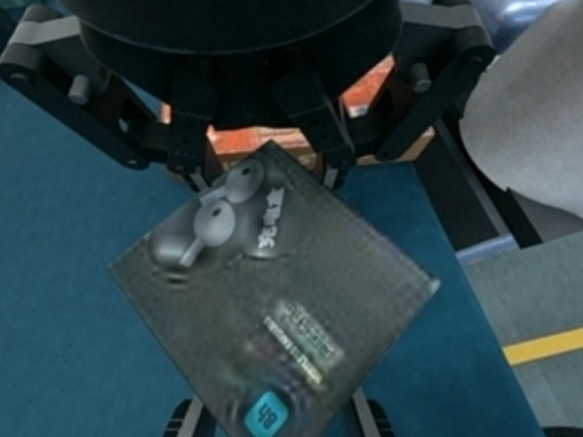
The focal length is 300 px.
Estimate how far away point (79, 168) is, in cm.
28.4
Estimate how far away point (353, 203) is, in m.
0.268
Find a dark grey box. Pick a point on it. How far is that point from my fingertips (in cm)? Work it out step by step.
Where the fingertips would meet: at (279, 408), depth ≈ 12.8 cm
Dark grey box: at (325, 278), depth ≈ 12.9 cm
Forward = object depth - fingertip depth = 12.9 - 12.8 = 0.1 cm
Right of the fingertips ≈ 2.0 cm
Down from the fingertips ≈ -5.6 cm
Distance = √(forward² + right² + down²) = √(0.1² + 2.0² + (-5.6)²) = 5.9 cm
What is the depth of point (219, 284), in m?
0.128
